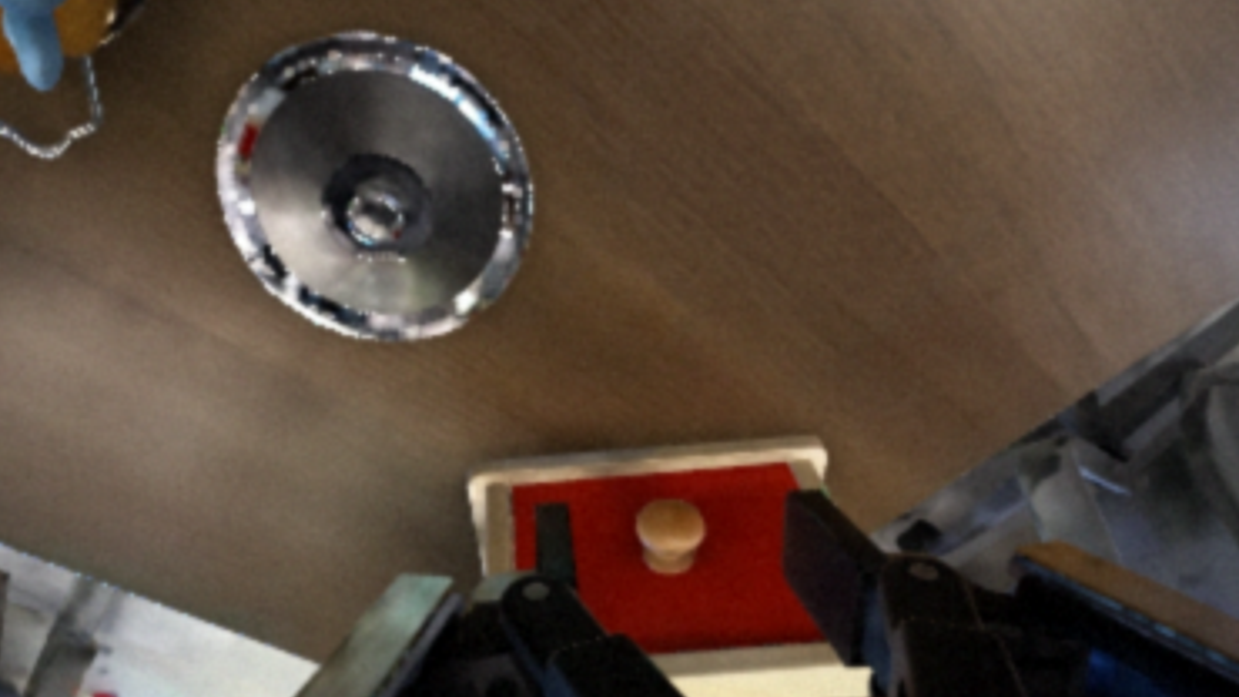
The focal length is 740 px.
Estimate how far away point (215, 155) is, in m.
0.23
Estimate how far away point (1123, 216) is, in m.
0.25
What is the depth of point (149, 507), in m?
0.32
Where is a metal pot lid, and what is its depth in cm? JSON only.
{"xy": [430, 169], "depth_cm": 22.8}
